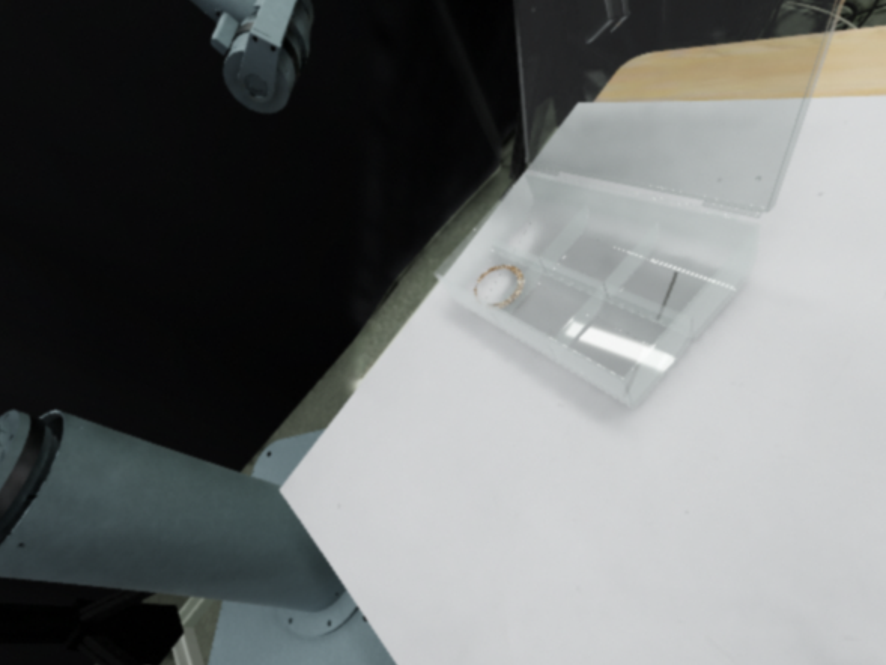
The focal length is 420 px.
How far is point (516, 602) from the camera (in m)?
0.25
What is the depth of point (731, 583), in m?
0.21
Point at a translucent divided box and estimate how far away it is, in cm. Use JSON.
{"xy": [593, 262], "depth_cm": 33.6}
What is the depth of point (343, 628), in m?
0.69
